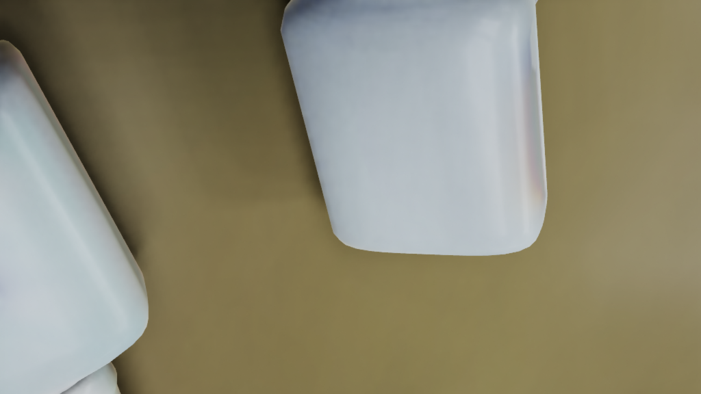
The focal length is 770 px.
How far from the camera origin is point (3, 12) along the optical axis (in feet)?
0.567

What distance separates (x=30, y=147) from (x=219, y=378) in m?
0.115

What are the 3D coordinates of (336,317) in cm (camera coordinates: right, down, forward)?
(-0.5, 3.9, 24.9)

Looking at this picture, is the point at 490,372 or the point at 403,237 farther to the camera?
the point at 490,372

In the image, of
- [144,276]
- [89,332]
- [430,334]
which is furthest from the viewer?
[430,334]

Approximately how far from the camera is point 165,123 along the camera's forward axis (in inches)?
7.78

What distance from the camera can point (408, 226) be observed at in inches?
7.56

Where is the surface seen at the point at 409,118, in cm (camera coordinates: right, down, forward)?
(1.3, -1.8, 17.3)

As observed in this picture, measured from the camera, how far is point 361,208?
7.61 inches

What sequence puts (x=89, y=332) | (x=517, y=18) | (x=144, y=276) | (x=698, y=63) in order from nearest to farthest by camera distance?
(x=517, y=18) → (x=89, y=332) → (x=144, y=276) → (x=698, y=63)

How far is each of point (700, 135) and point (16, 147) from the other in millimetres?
213

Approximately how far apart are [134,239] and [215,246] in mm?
23

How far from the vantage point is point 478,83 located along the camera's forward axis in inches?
6.45

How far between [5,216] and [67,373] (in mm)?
45

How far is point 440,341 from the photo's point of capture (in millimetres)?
270

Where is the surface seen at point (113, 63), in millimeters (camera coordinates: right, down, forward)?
(-57, -32, 186)

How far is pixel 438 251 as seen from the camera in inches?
7.67

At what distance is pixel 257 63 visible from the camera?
0.648ft

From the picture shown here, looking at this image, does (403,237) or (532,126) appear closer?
(532,126)

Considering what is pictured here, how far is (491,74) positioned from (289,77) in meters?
0.061

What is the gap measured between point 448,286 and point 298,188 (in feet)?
0.225

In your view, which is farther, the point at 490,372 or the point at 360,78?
the point at 490,372

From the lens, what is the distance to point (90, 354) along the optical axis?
7.18 inches
